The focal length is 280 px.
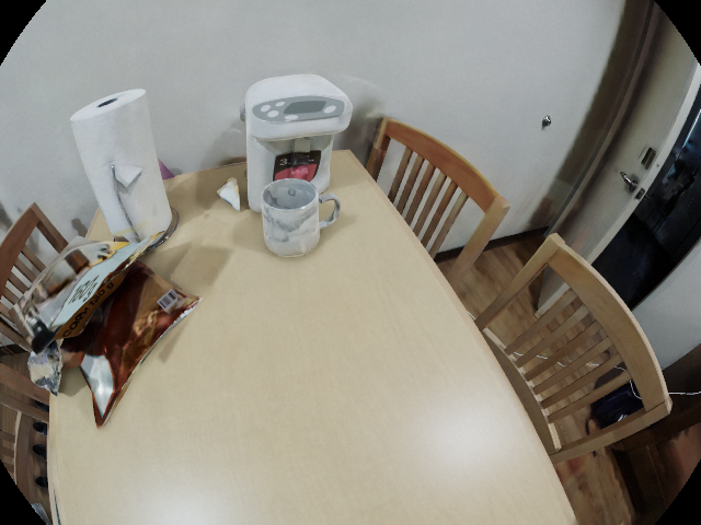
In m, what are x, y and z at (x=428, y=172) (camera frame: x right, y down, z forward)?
(0.214, -0.247, 0.711)

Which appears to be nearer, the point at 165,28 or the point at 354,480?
the point at 354,480

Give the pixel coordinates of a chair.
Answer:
(592, 296)

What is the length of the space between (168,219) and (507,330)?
1.553 meters

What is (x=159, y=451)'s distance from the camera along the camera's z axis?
237mm

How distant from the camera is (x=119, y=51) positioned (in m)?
0.338

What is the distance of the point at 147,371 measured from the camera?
30.4 cm

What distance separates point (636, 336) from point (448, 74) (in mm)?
865

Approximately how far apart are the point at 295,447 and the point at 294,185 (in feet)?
1.336

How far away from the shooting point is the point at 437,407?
0.329 m

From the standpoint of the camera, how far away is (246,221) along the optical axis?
0.524 m

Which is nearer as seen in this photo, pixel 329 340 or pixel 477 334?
pixel 329 340

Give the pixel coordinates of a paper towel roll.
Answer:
(130, 188)

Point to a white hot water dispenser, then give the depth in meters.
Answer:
[283, 135], 0.393 meters

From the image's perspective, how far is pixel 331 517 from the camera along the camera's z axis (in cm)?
22.3

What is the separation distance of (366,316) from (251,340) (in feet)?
0.573

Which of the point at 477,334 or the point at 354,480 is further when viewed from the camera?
the point at 477,334

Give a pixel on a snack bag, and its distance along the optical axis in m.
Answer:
[96, 267], 0.299 m

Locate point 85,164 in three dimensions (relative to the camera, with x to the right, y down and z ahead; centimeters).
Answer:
(-42.8, -15.9, 28.1)

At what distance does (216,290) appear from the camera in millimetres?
412

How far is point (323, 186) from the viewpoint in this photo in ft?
1.948
